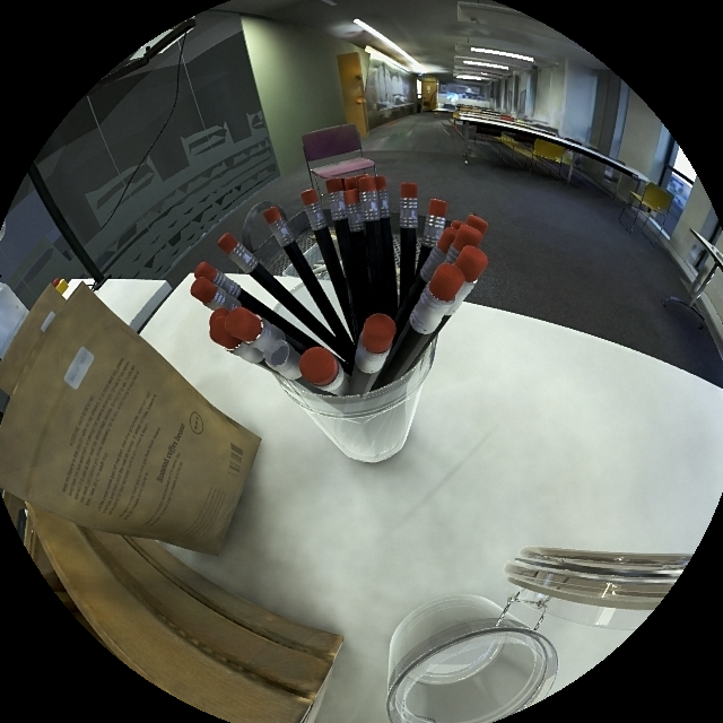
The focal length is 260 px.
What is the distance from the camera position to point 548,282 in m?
1.331

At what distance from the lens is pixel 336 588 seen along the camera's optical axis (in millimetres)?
151

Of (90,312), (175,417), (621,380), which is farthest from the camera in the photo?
(621,380)

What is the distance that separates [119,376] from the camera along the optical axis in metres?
0.110

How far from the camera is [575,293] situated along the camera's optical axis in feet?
4.153

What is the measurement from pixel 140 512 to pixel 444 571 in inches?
8.57

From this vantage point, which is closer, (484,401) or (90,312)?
(90,312)

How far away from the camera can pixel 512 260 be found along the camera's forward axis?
1.473m

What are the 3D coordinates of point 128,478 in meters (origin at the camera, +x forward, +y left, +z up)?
(0.105, 0.141, -0.071)

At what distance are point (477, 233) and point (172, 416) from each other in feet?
0.613

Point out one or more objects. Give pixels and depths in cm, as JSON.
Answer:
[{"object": "clear glass jar", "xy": [463, 638], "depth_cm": 6.8}, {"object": "black pencil", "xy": [304, 316], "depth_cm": 13.1}]

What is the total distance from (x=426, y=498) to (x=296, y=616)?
0.484 feet

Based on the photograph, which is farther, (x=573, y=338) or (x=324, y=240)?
(x=573, y=338)

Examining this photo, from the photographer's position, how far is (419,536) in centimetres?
16.9

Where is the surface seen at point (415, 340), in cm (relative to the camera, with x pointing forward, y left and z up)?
(7.3, -1.5, 0.6)

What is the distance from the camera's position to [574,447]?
18.4cm

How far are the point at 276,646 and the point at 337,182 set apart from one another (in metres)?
0.263

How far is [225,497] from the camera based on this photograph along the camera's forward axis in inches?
6.79
